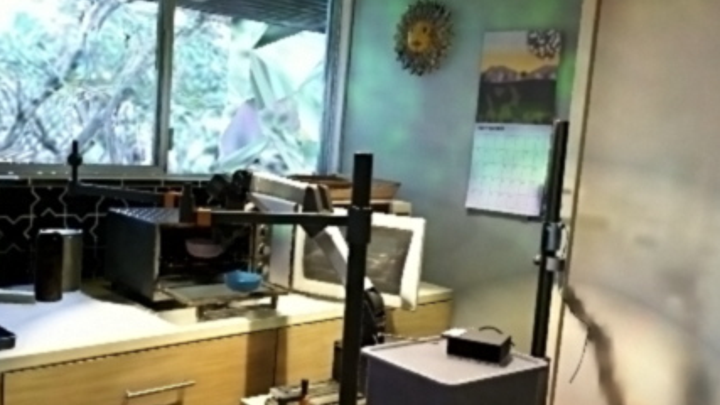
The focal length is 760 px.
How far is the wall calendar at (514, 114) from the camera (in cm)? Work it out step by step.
Physical size ≈ 60.7 cm
Opposite edges: (504, 212), (524, 30)
Size in pixels = √((524 − 504)² + (212 − 30)²) = 183 px
Depth = focal length × physical size / size in pixels = 760 × 60.7 / 183 = 252.1 cm
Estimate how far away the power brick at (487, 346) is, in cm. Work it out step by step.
Physical size ≈ 15.4 cm
Opposite edges: (446, 339), (510, 350)
Size in pixels = √((510 − 446)² + (350 − 339)²) = 65 px
Depth = focal length × physical size / size in pixels = 760 × 15.4 / 65 = 180.1 cm
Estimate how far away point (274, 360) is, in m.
2.229
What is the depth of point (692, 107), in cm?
214.1
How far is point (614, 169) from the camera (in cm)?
231.8
